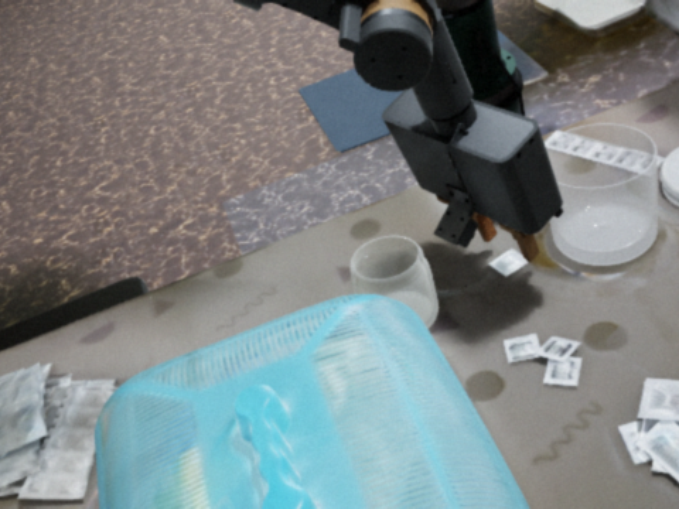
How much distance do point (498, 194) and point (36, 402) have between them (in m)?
0.457

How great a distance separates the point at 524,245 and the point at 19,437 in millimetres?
473

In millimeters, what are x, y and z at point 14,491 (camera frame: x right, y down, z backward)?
(-275, 201, -809)

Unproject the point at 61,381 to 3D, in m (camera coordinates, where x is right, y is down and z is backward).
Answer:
(-0.263, 0.120, -0.902)

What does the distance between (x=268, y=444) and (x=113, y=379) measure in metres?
0.352

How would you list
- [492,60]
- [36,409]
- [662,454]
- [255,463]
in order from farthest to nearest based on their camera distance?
[492,60], [36,409], [662,454], [255,463]

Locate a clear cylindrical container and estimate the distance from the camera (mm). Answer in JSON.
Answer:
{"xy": [599, 194], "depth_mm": 790}

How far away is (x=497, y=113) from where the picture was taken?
0.746 metres

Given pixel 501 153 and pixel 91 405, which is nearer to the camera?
pixel 501 153

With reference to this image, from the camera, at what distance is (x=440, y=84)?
2.333 feet

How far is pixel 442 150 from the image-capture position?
2.502 ft

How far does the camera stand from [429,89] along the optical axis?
0.715 metres

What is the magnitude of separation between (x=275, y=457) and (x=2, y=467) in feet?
1.192

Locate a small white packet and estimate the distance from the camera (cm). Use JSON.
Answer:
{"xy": [517, 259], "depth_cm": 87.5}

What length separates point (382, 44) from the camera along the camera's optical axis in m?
0.608

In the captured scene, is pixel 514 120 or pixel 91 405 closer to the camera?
pixel 514 120

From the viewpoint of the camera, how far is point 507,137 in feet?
2.375

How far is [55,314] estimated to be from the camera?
1.447 m

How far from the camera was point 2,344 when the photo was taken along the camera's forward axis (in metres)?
1.424
